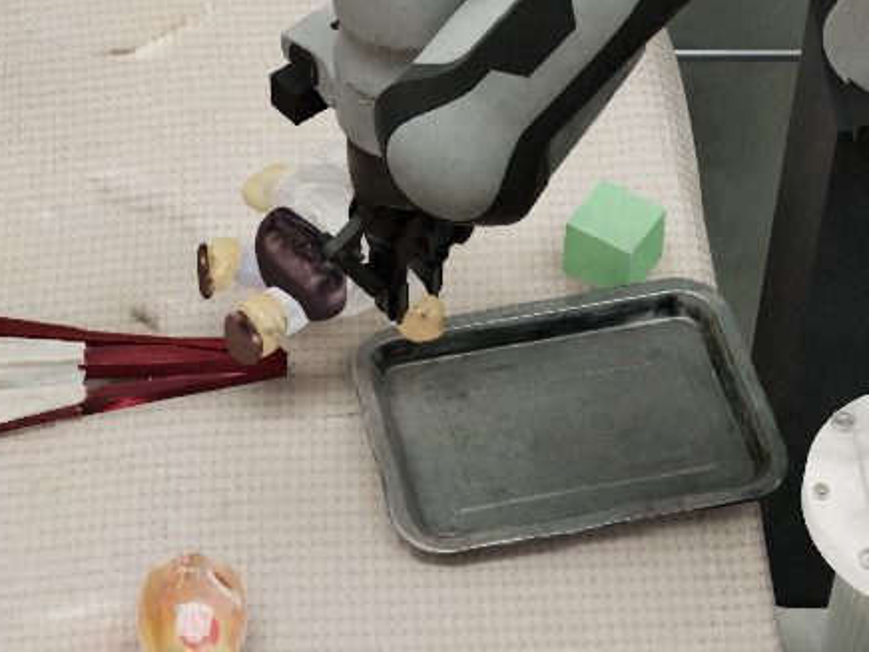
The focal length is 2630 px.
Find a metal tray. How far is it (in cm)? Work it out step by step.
Location: (680, 373)
Edge pixels: (371, 449), (759, 380)
Span in the image = √((759 − 371)² + (449 − 380)²) = 394 px
True span ≈ 25.8 cm
Depth = focal length × true span / span in the image = 2630 × 25.8 / 394 = 172.2 cm
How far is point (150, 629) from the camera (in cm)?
155.9
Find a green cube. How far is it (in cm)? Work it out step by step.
Location: (622, 252)
Edge pixels: (592, 284), (635, 193)
Span in the image = √((635 − 592)² + (284 − 193)²) = 101 px
True span ≈ 6.8 cm
Depth = focal length × true span / span in the image = 2630 × 6.8 / 101 = 177.1 cm
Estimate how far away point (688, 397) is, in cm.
172.3
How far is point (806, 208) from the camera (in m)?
2.02
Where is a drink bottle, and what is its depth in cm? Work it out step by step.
Location: (194, 603)
Edge pixels: (138, 601), (247, 601)
Span in the image = 247 − 138 = 109 px
True span ≈ 6.5 cm
Depth = focal length × true span / span in the image = 2630 × 6.5 / 109 = 156.8 cm
